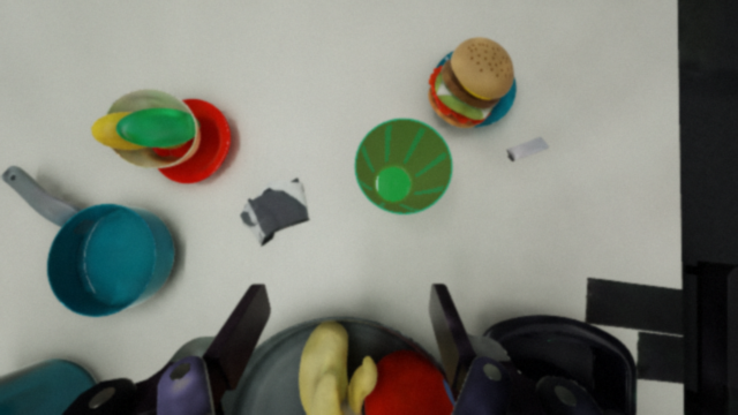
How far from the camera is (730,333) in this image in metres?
0.239

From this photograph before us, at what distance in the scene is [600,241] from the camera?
252 millimetres

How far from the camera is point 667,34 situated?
27.3cm

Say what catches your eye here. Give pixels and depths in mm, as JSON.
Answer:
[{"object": "green cup", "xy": [416, 152], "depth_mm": 219}, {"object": "green yellow toy", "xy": [166, 130], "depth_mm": 218}, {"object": "toy burger", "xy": [461, 96], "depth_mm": 210}, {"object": "teal frying pan", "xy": [102, 268], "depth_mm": 249}]

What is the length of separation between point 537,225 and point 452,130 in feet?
0.482

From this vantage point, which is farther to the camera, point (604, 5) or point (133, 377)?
point (604, 5)

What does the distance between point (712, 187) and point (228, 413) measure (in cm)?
196.7

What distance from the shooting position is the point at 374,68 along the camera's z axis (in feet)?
0.885

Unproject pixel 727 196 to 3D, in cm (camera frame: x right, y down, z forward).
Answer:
(168.6, -5.2, 103.9)

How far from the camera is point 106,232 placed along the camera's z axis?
252mm

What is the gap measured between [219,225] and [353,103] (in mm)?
213

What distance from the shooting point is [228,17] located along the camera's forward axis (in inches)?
10.86

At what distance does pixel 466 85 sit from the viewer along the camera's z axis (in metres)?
0.200

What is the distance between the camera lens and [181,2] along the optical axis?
27.8 cm

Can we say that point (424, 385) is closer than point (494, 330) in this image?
Yes

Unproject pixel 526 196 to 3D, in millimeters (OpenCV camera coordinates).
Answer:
(183, -13, 257)

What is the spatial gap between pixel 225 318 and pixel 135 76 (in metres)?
0.312

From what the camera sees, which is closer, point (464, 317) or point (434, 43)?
point (464, 317)
